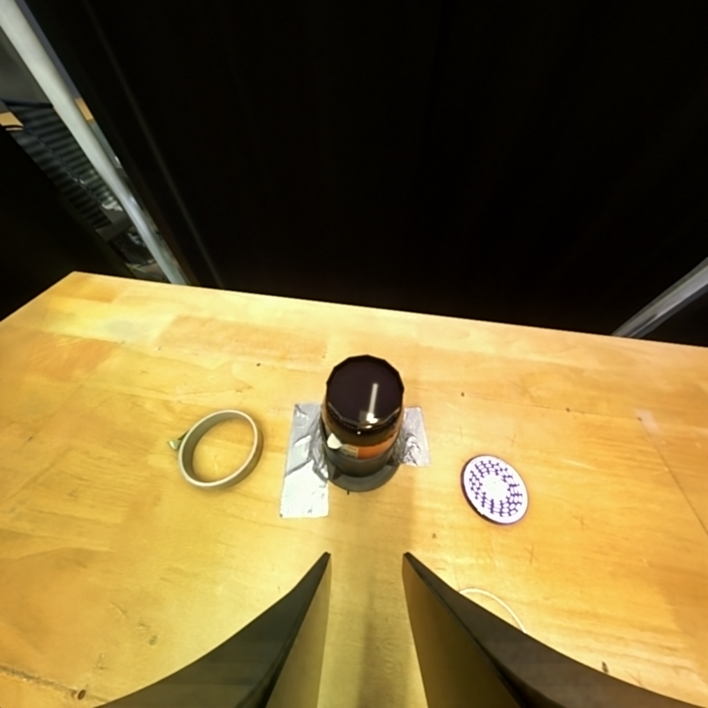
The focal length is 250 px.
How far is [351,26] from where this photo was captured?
0.328 m

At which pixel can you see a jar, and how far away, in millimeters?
(366, 421), 171 millimeters

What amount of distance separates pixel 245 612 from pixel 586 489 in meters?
0.357

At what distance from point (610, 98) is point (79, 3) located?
32.08 inches

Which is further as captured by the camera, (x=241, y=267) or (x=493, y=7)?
(x=241, y=267)

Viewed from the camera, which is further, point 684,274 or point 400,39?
point 684,274

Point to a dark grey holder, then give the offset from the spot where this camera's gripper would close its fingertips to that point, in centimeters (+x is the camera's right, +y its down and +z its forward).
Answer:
(347, 471), offset (-1.2, 3.9, 15.6)

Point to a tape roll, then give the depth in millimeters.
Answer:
(207, 422), 292 millimeters

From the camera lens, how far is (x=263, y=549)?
0.234 m

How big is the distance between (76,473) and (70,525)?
54mm

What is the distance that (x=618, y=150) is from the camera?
40.4 cm

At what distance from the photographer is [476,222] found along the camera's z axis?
54.5 cm

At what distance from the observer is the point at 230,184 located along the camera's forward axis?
566 mm

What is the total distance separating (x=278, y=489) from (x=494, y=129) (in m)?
0.646

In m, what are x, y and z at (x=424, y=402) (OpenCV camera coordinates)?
(0.094, 0.065, 0.327)

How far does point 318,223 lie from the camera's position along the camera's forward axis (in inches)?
22.63

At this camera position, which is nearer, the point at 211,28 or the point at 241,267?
the point at 211,28

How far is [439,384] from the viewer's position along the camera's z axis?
1.129ft

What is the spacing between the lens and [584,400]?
332 mm

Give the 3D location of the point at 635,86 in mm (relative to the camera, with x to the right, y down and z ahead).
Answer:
(405, -385, 354)
